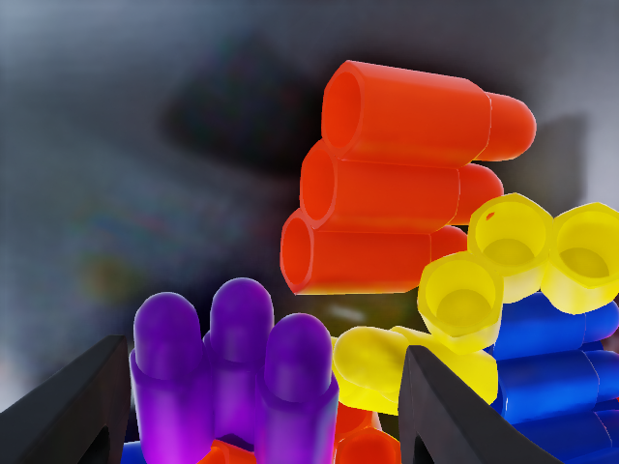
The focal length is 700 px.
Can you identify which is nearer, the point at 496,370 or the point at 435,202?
the point at 435,202

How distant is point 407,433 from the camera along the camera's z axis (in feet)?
0.366

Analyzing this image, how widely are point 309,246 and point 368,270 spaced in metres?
0.014

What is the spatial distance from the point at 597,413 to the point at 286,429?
8.0cm

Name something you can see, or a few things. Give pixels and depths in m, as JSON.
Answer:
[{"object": "purple block", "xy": [268, 367], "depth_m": 0.122}, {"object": "yellow block", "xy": [506, 250], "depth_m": 0.145}, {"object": "red-orange block", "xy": [411, 173], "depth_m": 0.118}]

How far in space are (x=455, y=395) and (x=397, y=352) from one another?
1.61 inches

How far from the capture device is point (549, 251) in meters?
0.122

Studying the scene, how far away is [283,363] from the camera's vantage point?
0.118 meters

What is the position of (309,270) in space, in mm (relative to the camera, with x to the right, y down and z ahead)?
(0, 7, 120)

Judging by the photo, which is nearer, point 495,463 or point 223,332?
point 495,463

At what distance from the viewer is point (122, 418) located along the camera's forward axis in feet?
0.369

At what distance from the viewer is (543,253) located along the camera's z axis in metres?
0.122

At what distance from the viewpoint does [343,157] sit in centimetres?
11.1

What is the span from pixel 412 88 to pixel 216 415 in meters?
0.074

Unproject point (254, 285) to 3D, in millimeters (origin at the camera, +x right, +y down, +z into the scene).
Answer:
(-10, 10, 127)

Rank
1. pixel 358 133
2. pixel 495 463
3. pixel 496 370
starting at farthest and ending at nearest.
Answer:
1. pixel 496 370
2. pixel 358 133
3. pixel 495 463

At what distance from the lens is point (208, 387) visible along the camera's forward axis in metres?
0.131

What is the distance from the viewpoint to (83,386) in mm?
91
